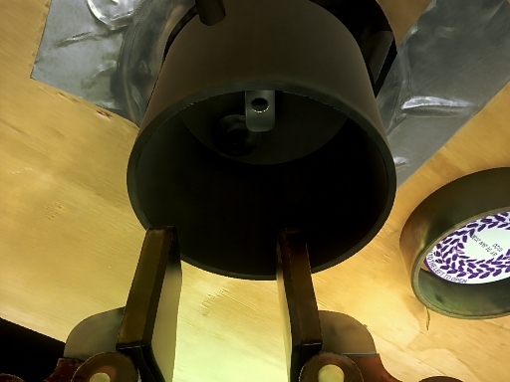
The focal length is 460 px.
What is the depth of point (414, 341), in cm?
30.7
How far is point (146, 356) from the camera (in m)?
0.09
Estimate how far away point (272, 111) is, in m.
0.18
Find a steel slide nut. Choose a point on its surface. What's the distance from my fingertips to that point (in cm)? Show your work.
Where the fingertips would meet: pixel (228, 246), depth ≈ 12.7 cm
Steel slide nut: pixel (264, 119), depth ≈ 18.2 cm
Ahead = object depth − fingertip depth = 18.2 − 12.7 = 5.5 cm
Right of the fingertips ≈ 1.1 cm
Down from the fingertips ≈ -4.4 cm
Straight-line distance = √(ahead² + right² + down²) = √(5.5² + 1.1² + (-4.4)²) = 7.1 cm
